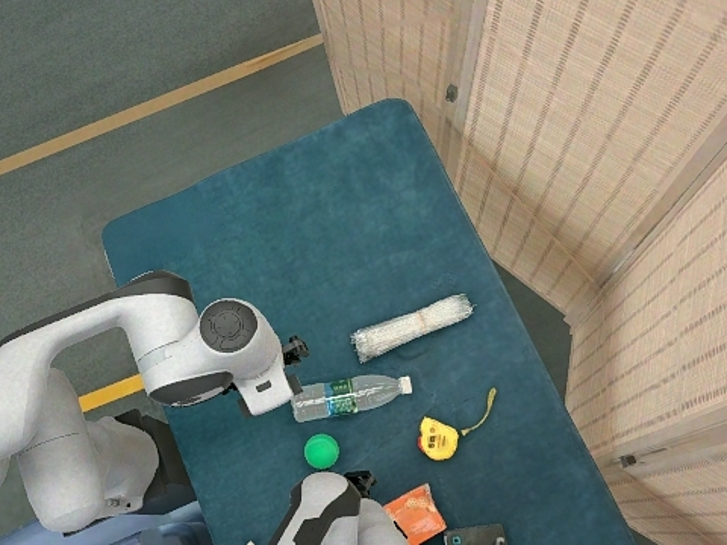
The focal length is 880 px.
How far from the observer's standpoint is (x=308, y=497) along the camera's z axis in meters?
1.20

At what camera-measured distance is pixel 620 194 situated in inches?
64.71

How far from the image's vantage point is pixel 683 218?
1459 millimetres

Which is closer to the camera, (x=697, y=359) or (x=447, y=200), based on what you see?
(x=697, y=359)

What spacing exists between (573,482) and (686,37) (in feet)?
2.73

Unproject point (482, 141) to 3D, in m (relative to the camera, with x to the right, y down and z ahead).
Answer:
(0.255, -0.281, 1.891)

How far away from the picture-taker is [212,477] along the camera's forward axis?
65.05 inches

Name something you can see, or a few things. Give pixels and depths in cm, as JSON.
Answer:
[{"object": "yellow tape measure", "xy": [439, 442], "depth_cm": 161.7}, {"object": "clear water bottle", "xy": [364, 389], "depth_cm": 162.1}, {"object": "green ball", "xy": [321, 447], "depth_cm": 159.9}]

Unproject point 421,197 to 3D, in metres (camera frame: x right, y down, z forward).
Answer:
(0.118, -0.152, 1.788)

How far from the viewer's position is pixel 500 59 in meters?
1.56

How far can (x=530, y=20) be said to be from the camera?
1.39 meters

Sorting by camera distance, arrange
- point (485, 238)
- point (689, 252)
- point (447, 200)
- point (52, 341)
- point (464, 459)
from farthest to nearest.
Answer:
point (485, 238)
point (447, 200)
point (464, 459)
point (689, 252)
point (52, 341)

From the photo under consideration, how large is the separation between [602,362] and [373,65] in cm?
86.4

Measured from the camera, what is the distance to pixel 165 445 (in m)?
1.74

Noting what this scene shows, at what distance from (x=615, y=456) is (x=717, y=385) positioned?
0.54 m

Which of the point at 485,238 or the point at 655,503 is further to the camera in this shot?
the point at 485,238

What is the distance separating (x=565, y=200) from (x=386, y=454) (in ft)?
2.12

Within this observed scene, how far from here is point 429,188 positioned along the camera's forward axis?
1.79 metres
